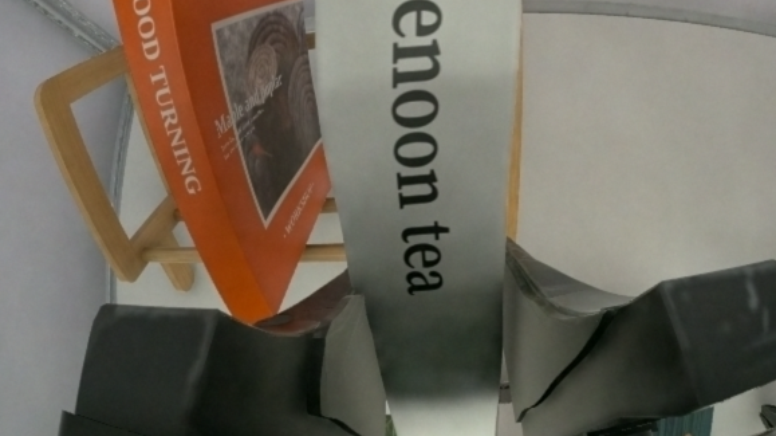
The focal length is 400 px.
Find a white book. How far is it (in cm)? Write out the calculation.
Location: (426, 124)
Edges: (319, 116), (514, 107)
Size in pixels = √((514 - 319)² + (116 - 107)²) = 195 px
Real size ≈ 3.8 cm
Depth = focal length × real size / size in pixels = 400 × 3.8 / 195 = 7.8 cm
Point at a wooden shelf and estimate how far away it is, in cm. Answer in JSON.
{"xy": [60, 95], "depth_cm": 21.6}
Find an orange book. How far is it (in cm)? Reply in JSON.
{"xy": [237, 24], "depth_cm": 20.0}
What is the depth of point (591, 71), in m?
0.423
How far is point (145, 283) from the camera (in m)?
0.410
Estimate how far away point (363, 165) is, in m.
0.079
